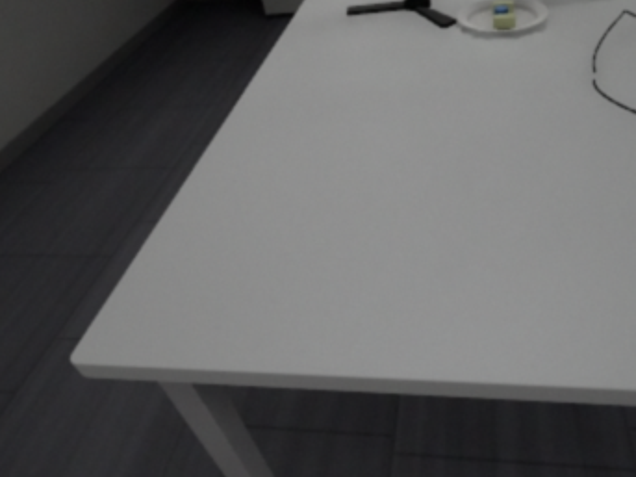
Which is farther away in this picture, the spot at [184, 399] or the white dish located at [534, 12]? The white dish located at [534, 12].
Could you figure out which of the spot at [84, 192] and the spot at [473, 21] is farther away? The spot at [84, 192].
what depth is the spot at [15, 476] at
Round it. ~131 cm.
hey which is further back, the spot at [527, 62] or the spot at [503, 4] The spot at [503, 4].
